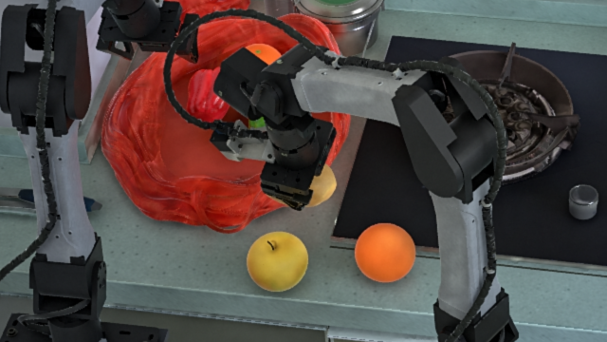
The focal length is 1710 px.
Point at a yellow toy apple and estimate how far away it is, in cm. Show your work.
Position in the image: (274, 260)
Edge pixels: (246, 261), (308, 261)
Size in pixels = 308 − 246 = 62 px
True size ≈ 8.0 cm
Depth = focal length × true size / size in pixels = 1710 × 8.0 / 62 = 220.6 cm
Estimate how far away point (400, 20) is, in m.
2.684
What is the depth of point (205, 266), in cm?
229.1
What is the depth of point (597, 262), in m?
2.261
